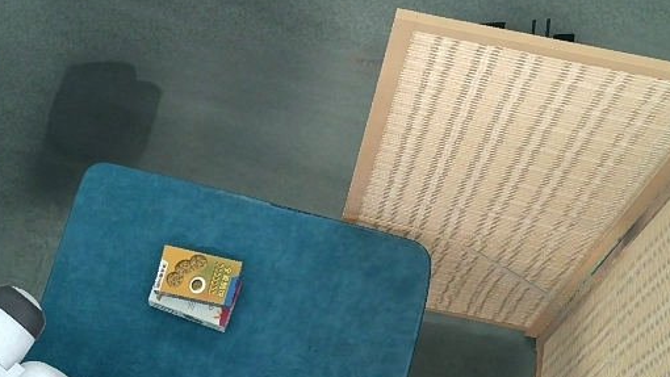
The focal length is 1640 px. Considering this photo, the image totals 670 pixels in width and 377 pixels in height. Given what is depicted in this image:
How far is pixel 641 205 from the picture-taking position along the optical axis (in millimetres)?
2843

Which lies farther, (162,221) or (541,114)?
(162,221)

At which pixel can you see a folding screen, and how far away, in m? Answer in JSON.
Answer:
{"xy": [482, 164], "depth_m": 2.794}

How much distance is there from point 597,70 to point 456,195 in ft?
2.327

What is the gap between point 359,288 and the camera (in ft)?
10.378

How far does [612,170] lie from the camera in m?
2.696

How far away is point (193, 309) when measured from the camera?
308.7cm

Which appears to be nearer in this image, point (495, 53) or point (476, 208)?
point (495, 53)

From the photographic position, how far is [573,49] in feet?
7.467

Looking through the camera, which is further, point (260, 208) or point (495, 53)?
point (260, 208)

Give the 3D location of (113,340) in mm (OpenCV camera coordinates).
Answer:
(-419, 289, 3108)

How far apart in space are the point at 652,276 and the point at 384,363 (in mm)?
609

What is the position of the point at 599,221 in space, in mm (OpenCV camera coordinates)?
(479, 59, 2967)

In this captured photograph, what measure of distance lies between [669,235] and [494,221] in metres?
0.497

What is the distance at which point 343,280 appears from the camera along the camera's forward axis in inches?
124.66

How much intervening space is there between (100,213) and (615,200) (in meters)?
1.001

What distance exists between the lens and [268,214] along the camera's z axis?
3198 mm

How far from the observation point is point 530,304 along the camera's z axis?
3.635 meters
